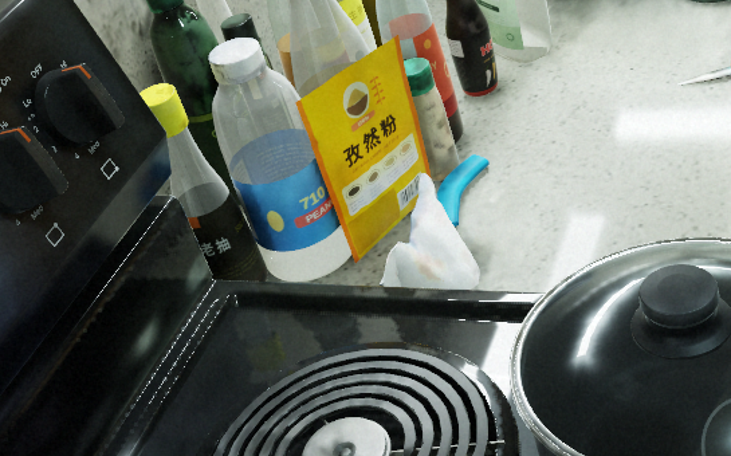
- distance between the yellow spice packet seen at 357,160 and the small black bottle seen at 464,55: 0.233 metres
- distance between the glass lid seen at 613,339 and the clear oil bottle seen at 275,197: 0.415 metres
- distance between point 625,63 and the white cloth seen at 436,255: 0.352 metres
- distance between point 46,140 and point 443,302: 0.305 metres
- distance between point 234,50 and point 427,248: 0.226 metres
- distance between point 506,125 and point 606,225: 0.205 metres
- the clear oil bottle seen at 275,197 distance from lens: 0.985 metres
- viewer distance to the white cloth seen at 436,255: 0.977 metres
